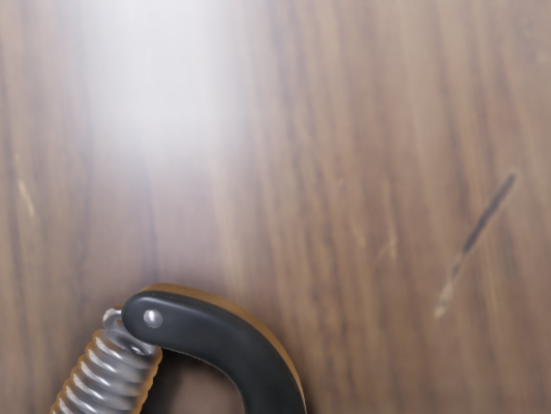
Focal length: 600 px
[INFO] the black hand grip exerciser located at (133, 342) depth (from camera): 0.137 m.
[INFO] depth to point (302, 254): 0.141 m.
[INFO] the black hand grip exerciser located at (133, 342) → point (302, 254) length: 0.044 m.
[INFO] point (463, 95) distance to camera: 0.139 m.
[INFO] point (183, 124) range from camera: 0.140 m.
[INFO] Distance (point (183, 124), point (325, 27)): 0.040 m.
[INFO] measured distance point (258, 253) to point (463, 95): 0.061 m.
